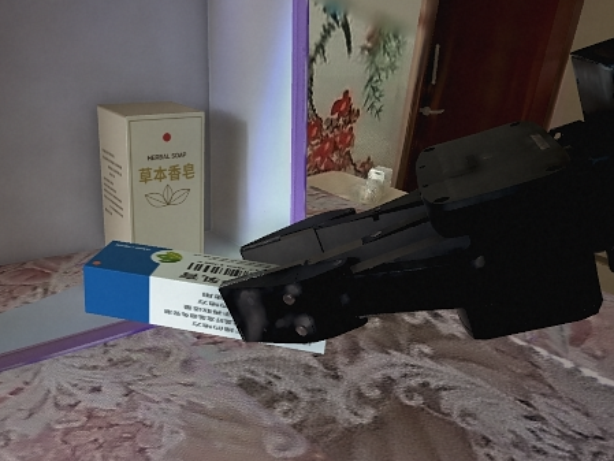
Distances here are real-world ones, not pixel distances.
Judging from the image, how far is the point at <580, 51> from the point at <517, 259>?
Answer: 8.2 cm
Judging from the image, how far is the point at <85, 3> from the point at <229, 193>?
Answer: 15.7 cm
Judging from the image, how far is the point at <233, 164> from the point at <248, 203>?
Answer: 3.1 cm
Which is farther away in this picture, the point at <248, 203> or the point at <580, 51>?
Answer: the point at <248, 203>
